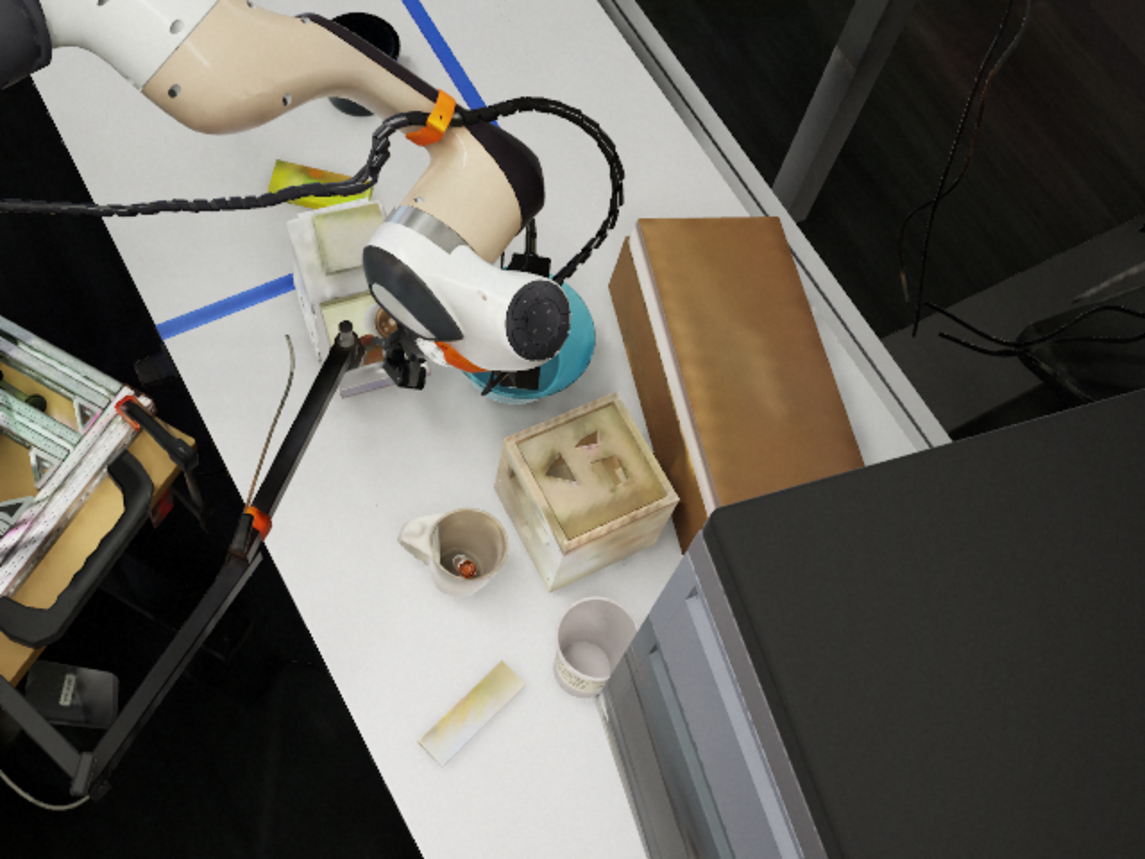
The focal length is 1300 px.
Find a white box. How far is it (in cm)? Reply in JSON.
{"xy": [310, 280], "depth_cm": 146.0}
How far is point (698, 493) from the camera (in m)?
1.433
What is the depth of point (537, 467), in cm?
139.8
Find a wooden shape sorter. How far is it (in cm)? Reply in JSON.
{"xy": [584, 501], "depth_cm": 138.8}
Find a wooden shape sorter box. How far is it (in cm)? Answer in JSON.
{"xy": [510, 482], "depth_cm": 144.9}
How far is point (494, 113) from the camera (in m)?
1.113
